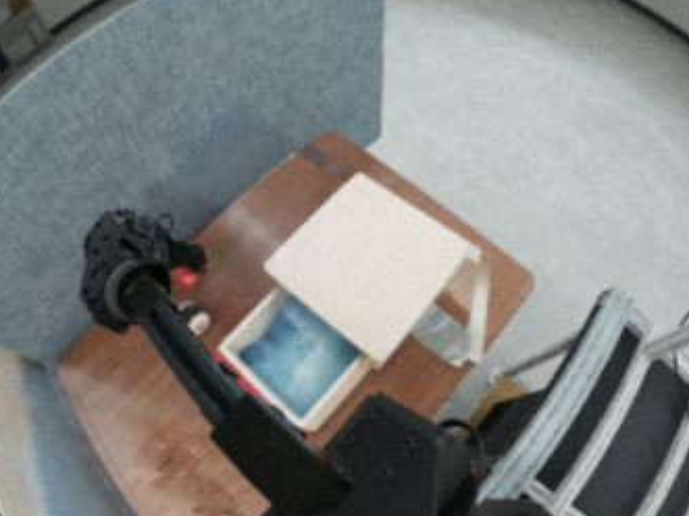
In this picture, how far from the camera is the wooden drawer box at pixel [359, 281]? Reply in plain English.
Roughly 14.0 inches from the viewpoint.
Determine the distance from the wooden drawer box at pixel [359, 281] to the spot at [44, 211]. Reply in plain English.
~13.8 inches
how about the spot at [490, 336], is it farther than 9 inches from the camera
(Y/N)
Y.
I'd like to know the distance between the spot at [498, 231] and the spot at [384, 381]. Reply in plain English.
Close to 40.3 inches.
